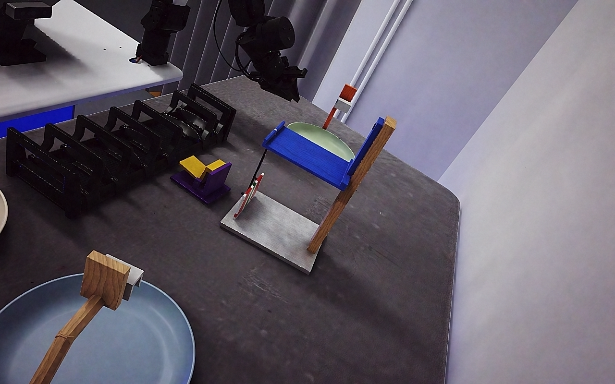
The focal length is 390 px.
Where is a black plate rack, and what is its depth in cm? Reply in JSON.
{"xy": [82, 167], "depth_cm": 59.7}
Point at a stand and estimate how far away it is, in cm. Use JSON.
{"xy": [269, 219], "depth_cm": 70.0}
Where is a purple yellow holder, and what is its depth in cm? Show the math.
Position in the image: (209, 181)
Edges: (184, 159), (229, 191)
Size in pixels = sqrt((229 - 184)^2 + (191 - 159)^2) = 55 px
Physical size: about 9.8 cm
Distance = focal length * physical size / size in pixels = 390 * 9.8 / 55 = 69.5 cm
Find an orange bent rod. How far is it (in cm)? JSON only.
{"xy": [346, 100], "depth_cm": 92.8}
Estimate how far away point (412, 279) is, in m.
0.764
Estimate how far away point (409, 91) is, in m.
1.793
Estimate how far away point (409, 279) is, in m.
0.760
